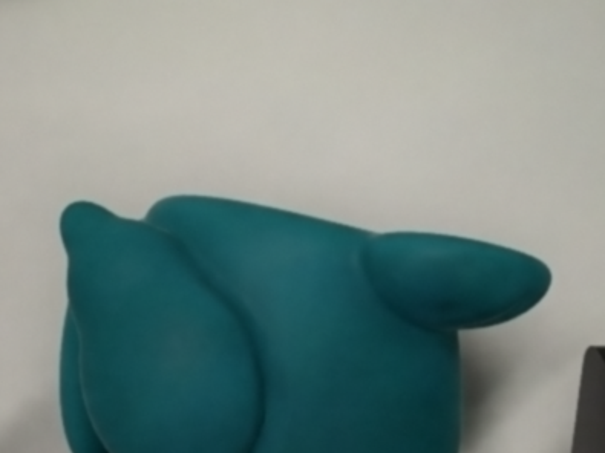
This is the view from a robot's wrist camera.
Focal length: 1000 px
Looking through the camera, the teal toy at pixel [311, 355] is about 11.3 centimetres away.
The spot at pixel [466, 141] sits 18.2 centimetres from the camera.
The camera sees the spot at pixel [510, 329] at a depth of 16.6 centimetres.
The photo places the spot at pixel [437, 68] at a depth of 19.0 centimetres.
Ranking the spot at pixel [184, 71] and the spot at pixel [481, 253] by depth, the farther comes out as the spot at pixel [184, 71].
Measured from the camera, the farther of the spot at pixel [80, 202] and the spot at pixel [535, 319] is the spot at pixel [535, 319].
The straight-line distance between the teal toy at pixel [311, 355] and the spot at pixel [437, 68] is 9.2 centimetres.
